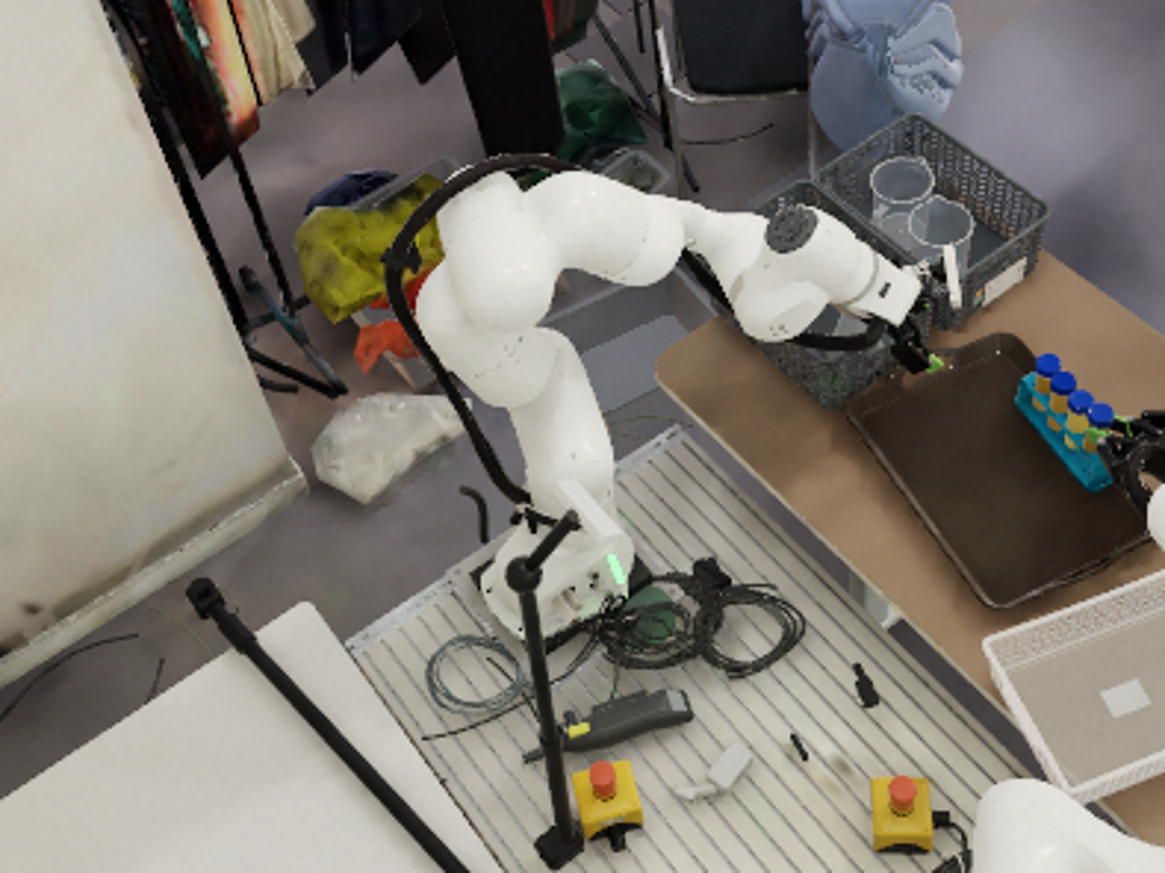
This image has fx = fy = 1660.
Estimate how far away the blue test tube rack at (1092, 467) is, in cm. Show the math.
Real size: about 18.7 cm
Opposite edges: (1020, 382), (1105, 486)
Size in the image = sqrt((1105 - 1020)^2 + (486 - 382)^2) = 134 px
Distance from the camera = focal length * real size / size in the image = 1660 * 18.7 / 134 = 231.7 cm
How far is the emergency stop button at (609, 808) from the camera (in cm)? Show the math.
Real size: about 12.3 cm
Opposite edges: (598, 761), (620, 852)
Size in the image = sqrt((620 - 598)^2 + (852 - 761)^2) = 94 px
Distance from the camera = focal length * real size / size in the image = 1660 * 12.3 / 94 = 217.2 cm
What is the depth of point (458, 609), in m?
2.38
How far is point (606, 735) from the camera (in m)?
2.18
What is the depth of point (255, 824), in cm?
204.8
